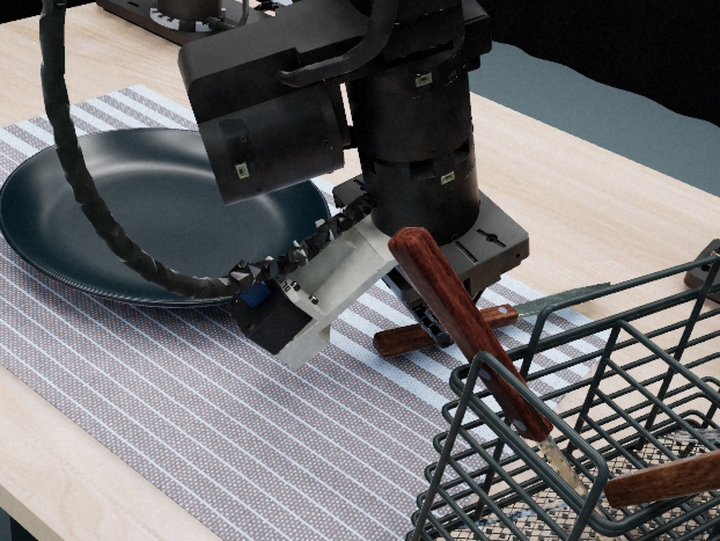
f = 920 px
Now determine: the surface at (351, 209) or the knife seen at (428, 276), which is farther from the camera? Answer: The surface at (351, 209).
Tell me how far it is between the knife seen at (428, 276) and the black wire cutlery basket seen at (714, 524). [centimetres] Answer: 14.7 centimeters.
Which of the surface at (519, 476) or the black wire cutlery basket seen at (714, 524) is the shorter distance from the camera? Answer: The black wire cutlery basket seen at (714, 524).
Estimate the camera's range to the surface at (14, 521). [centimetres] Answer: 106.9 centimeters.
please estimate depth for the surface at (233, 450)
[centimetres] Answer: 46.4 centimeters.
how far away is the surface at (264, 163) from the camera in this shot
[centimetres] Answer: 40.1 centimeters.
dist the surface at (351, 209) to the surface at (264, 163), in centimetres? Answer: 6.9 centimeters.
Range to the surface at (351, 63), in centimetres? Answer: 37.5 centimeters.
